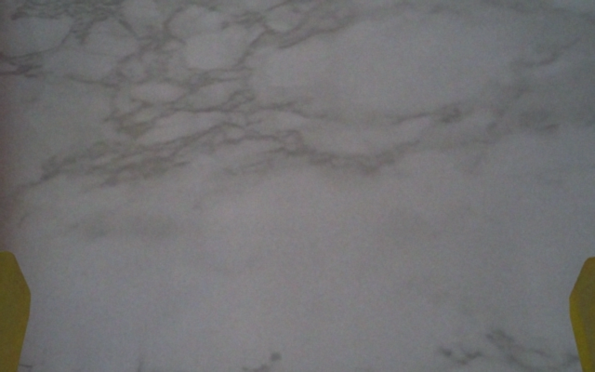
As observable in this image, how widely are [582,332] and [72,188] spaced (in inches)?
9.27

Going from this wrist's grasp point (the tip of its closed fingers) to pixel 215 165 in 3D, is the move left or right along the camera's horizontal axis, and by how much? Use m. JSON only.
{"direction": "left", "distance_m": 0.038}

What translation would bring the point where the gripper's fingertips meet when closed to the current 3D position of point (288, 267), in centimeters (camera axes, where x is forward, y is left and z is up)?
(15.6, 0.4, -2.1)

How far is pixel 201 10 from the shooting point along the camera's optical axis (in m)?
0.322

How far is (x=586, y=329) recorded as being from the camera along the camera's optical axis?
106 millimetres

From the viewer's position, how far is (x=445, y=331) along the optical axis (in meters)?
0.251

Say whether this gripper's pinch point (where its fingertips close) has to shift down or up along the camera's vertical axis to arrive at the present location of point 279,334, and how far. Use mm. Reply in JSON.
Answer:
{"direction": "down", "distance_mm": 46}

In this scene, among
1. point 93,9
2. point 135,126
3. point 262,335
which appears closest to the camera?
point 262,335

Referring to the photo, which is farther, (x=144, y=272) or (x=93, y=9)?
(x=93, y=9)

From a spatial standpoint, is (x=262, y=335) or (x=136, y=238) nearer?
(x=262, y=335)

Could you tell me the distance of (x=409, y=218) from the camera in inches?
10.66

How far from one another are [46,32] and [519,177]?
23.8 centimetres

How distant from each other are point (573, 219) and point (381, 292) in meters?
0.085

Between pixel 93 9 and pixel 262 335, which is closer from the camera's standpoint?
pixel 262 335

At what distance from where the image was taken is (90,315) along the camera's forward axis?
0.265 metres

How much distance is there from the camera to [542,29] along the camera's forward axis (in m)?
0.302

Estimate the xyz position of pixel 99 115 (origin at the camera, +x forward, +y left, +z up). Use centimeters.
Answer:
(30.2, 9.3, 3.3)

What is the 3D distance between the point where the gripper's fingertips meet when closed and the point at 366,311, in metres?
0.154

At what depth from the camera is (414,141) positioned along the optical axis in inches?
11.19

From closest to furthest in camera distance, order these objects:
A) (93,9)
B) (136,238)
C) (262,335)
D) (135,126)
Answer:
(262,335), (136,238), (135,126), (93,9)

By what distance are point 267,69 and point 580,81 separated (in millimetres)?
143

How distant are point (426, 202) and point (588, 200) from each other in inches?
2.64

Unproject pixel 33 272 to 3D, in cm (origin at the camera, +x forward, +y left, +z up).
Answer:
(27.4, 11.3, -3.7)

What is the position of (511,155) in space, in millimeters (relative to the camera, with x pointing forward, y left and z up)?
(278, -93, 13)

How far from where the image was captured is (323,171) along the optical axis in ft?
0.926

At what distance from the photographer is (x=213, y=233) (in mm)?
275
